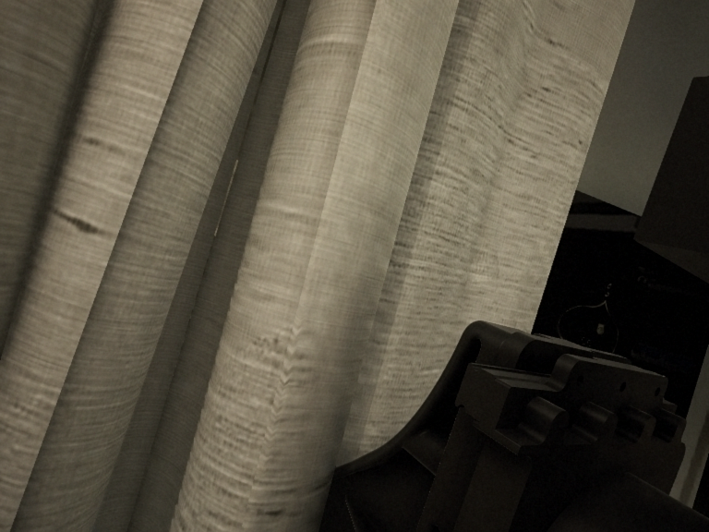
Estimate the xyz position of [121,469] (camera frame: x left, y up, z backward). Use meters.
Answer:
(0.095, -0.083, -0.196)

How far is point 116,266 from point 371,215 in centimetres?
6.8

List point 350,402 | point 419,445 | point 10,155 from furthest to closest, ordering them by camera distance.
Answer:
point 350,402 > point 419,445 > point 10,155

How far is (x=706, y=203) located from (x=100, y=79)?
0.128 m

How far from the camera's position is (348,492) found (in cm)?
16.5

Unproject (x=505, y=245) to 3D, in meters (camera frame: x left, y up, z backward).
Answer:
(-0.074, 0.010, -0.236)

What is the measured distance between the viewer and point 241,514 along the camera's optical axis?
0.426 feet

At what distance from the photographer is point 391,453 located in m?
0.139

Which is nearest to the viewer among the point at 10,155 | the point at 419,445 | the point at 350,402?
the point at 10,155

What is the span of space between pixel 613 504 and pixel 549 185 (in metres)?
0.177

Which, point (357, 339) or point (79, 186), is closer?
point (79, 186)

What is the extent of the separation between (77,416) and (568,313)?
5.565 ft

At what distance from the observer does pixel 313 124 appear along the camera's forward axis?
135 millimetres

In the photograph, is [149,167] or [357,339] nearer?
[149,167]

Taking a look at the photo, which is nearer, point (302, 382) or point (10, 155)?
point (10, 155)

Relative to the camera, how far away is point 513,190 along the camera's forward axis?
0.767 ft

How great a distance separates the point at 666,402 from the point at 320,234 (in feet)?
0.342

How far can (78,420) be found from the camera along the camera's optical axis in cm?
12.3

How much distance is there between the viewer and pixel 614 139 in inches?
63.74

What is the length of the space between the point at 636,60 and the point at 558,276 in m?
0.772

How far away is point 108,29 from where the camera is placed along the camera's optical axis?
0.120m

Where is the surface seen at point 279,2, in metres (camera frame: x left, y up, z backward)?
(0.032, 0.114, -0.207)

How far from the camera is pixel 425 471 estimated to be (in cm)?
13.9
